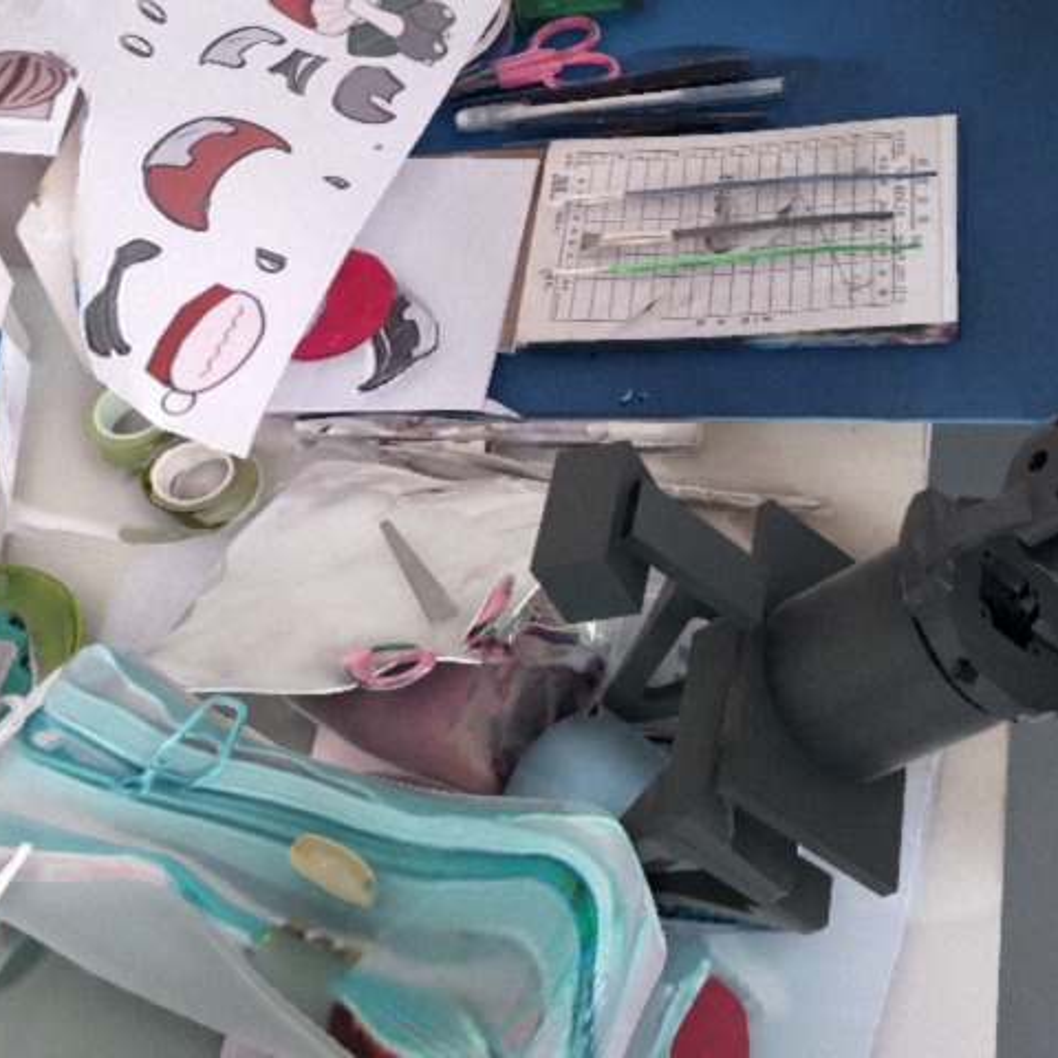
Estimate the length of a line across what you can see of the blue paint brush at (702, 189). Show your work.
Actual size ~ 15.9 cm
Edges: (553, 202), (935, 171)
Size in pixels = sqrt((935 - 553)**2 + (202 - 171)**2) = 383 px
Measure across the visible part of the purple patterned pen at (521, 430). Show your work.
Actual size ~ 16.2 cm
Edges: (295, 424), (700, 436)
Size in pixels = sqrt((700 - 295)**2 + (436 - 424)**2) = 405 px
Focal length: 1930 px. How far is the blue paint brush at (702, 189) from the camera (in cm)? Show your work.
Distance from the camera = focal length * actual size / size in pixels = 1930 * 15.9 / 383 = 80.1 cm
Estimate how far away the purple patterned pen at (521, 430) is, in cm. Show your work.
Distance from the camera = focal length * actual size / size in pixels = 1930 * 16.2 / 405 = 77.2 cm
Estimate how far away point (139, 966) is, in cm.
56.3
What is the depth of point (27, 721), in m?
0.582
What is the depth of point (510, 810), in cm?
53.7
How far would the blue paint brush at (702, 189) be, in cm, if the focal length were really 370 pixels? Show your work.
Distance from the camera = focal length * actual size / size in pixels = 370 * 15.9 / 383 = 15.4 cm
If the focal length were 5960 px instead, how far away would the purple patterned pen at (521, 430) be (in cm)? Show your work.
Distance from the camera = focal length * actual size / size in pixels = 5960 * 16.2 / 405 = 238.4 cm
